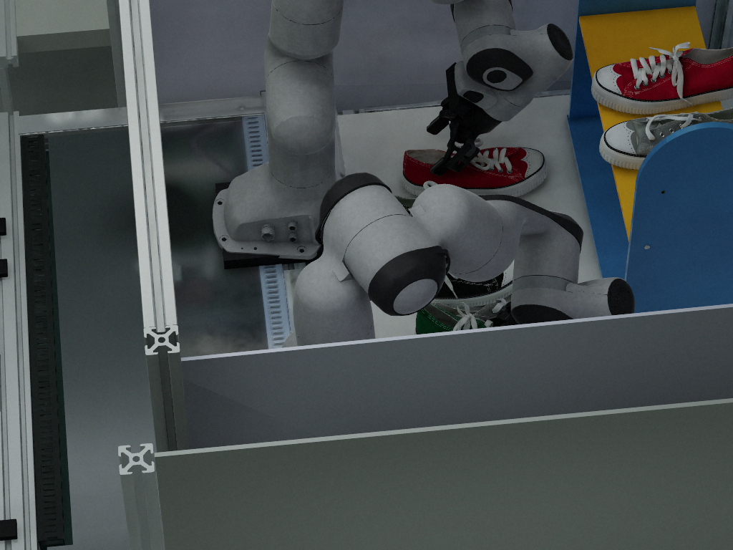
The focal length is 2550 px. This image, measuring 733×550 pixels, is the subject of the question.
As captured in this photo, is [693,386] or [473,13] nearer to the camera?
[693,386]

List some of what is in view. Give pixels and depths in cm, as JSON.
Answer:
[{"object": "red shoe", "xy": [691, 66], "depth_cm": 412.1}]

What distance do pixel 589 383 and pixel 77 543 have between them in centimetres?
109.2

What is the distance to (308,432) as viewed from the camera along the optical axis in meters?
3.190

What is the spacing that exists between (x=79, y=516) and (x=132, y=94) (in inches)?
39.40

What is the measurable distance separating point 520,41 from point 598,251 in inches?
16.19

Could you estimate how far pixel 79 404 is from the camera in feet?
13.475

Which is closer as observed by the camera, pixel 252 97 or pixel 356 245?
pixel 356 245

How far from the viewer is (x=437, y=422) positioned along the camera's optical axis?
3207mm

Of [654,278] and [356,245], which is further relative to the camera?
[654,278]

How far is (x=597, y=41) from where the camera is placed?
13.879 feet

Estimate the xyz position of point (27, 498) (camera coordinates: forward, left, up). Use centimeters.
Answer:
(400.5, 53.3, -35.2)

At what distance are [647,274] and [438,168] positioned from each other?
1.506 ft

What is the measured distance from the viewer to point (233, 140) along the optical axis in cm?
445.3

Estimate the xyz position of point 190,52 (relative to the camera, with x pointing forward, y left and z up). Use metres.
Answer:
(4.432, 0.306, 0.387)

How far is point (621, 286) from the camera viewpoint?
3.742 meters

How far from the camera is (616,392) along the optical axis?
3201mm

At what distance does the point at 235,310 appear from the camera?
422.4 cm
